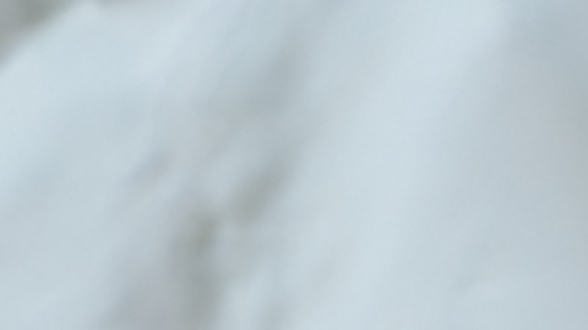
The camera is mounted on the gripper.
Going straight from the surface at (87, 156) to the surface at (429, 253) covers two hundred twenty-two millimetres.
Comparing the surface at (433, 253) with the surface at (52, 257), the nearer to the camera is the surface at (52, 257).
In this image, the depth of the surface at (136, 123) is roughly four hundred ten millimetres.
In this photo, of the surface at (87, 156) and the surface at (539, 272), the one closer to the camera is the surface at (87, 156).
